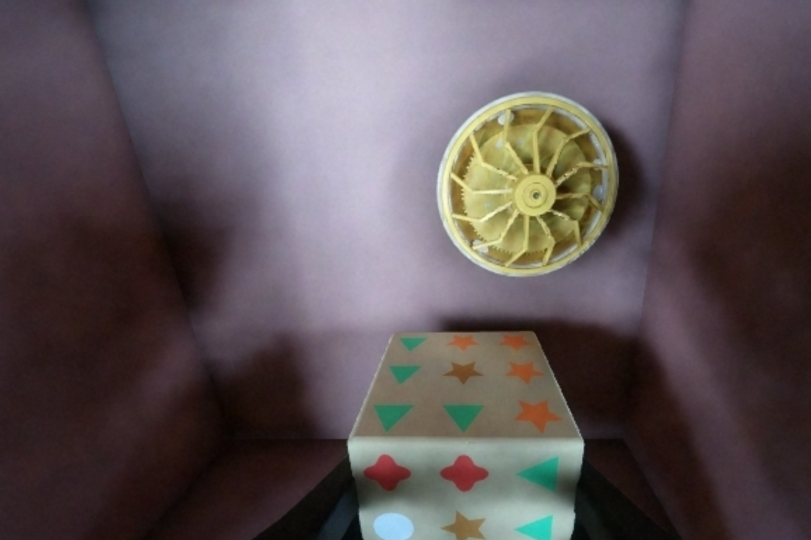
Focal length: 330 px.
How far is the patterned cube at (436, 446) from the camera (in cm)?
6.7
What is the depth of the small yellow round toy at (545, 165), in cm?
8.6
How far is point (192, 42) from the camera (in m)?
0.106
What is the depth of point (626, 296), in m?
0.126
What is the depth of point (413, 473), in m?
0.070
